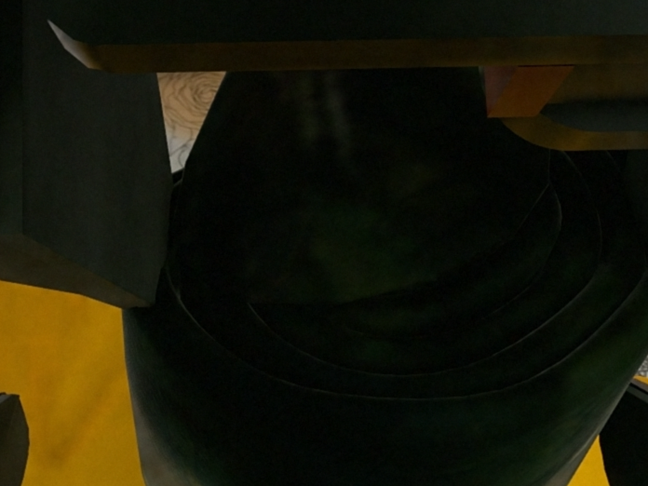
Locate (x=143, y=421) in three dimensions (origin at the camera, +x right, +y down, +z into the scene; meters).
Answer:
(-0.025, 0.025, 0.132)

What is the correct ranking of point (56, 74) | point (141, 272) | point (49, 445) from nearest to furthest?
1. point (56, 74)
2. point (141, 272)
3. point (49, 445)

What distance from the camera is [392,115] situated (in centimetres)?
12.6

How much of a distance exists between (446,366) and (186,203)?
3.8cm

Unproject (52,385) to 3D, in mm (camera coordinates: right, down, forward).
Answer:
(-83, 44, 292)

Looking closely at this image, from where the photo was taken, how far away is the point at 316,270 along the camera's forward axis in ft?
0.377

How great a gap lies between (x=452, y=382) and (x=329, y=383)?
0.014 metres

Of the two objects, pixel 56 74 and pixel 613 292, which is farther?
pixel 613 292

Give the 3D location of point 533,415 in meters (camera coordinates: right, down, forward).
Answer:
(0.022, 0.018, 0.100)

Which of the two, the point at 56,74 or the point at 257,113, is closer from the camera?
the point at 56,74

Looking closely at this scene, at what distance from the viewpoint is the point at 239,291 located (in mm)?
115

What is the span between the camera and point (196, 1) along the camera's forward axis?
0.129 feet

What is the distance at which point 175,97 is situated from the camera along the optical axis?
387 millimetres

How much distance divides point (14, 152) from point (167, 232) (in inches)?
2.14

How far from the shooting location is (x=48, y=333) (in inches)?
11.71

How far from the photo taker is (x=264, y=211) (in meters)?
0.119

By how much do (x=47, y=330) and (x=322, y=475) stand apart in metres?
0.211

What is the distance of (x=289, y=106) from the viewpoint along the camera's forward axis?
0.419 feet

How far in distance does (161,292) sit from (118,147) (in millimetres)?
23

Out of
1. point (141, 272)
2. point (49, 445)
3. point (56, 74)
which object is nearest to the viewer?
point (56, 74)

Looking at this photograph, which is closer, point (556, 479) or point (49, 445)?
point (556, 479)

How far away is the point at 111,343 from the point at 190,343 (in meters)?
0.202

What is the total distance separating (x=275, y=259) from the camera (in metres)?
0.116
